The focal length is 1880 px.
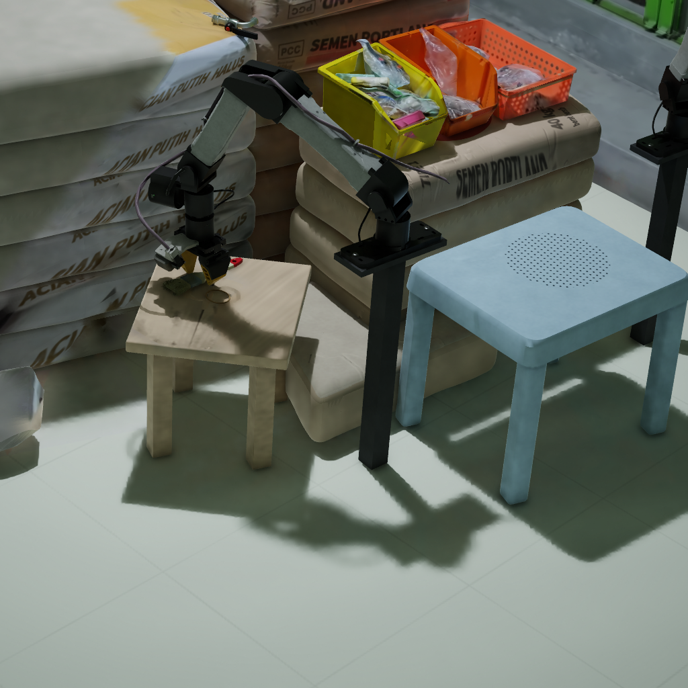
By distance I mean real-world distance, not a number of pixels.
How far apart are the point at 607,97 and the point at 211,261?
66.48 inches

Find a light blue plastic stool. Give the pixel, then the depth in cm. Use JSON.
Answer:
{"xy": [575, 260], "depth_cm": 373.8}

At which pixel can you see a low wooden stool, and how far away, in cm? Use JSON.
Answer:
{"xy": [160, 334], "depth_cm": 357.6}

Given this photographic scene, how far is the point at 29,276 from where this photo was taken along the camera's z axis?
149.48 inches

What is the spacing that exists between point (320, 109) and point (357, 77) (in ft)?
1.161

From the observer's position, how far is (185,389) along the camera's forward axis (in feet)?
12.918

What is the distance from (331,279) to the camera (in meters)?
3.995

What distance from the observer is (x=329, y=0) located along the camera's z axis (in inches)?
154.71

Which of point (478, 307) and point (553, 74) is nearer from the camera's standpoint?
point (478, 307)

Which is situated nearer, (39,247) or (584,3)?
(39,247)

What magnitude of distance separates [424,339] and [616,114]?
1377mm

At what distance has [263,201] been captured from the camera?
13.387 feet

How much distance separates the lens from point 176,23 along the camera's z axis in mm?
3792

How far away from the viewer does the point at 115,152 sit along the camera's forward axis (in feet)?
12.271

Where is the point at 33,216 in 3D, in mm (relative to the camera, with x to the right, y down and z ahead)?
(-617, -253, 3723)

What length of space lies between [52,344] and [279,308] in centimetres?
55.0

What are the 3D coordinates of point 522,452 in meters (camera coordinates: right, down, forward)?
(0.344, 0.209, 3.612)

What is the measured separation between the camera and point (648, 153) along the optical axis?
388.3 cm

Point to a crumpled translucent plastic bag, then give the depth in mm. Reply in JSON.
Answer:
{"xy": [392, 67], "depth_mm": 3818}
